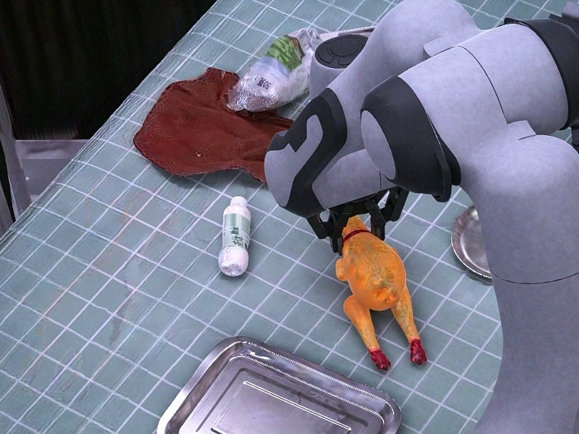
In this picture, how far from the camera is the white bottle at (237, 221)? No need to be exact. Don't use digits. Two hundred twenty-five centimetres
From where this photo was taken, how far away is the orange rubber chicken at (363, 258)? No need to be exact. Don't use digits. Two hundred fifteen centimetres
How far is it from the crumpled plastic bag at (292, 78) over to pixel (256, 351)? No need to be exact. Don't use digits. Forty-four centimetres
